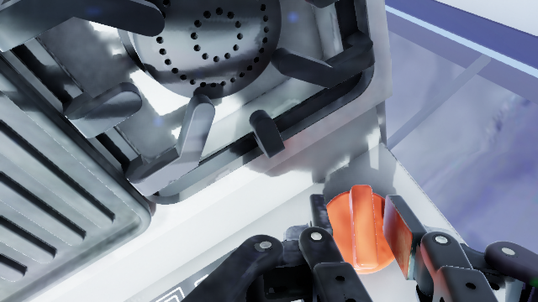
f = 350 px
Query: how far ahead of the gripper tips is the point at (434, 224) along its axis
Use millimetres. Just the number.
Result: 12
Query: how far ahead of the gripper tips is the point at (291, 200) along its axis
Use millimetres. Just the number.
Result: 26
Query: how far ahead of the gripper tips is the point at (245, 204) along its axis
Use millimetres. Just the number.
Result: 14
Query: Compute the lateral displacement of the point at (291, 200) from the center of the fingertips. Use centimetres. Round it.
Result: left 3
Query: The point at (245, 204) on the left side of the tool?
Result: yep
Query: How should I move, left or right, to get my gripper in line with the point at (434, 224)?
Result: right
